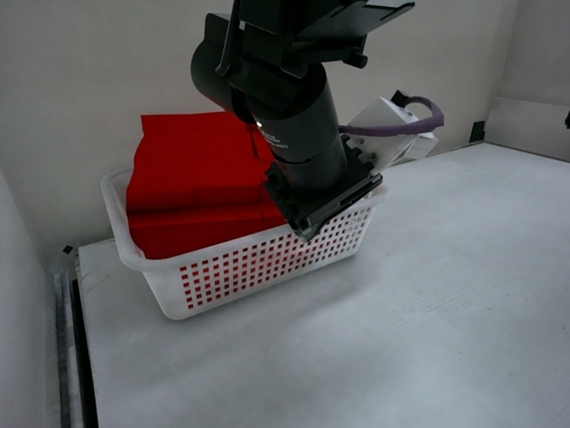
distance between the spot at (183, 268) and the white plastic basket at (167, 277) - 88 mm.
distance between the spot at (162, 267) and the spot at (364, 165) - 203 mm.
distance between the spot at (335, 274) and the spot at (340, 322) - 89 mm.
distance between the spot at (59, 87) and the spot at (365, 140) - 418 mm.
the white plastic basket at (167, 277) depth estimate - 335 mm.
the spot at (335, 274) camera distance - 472 mm.
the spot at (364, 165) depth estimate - 302 mm.
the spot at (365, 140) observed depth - 310 mm.
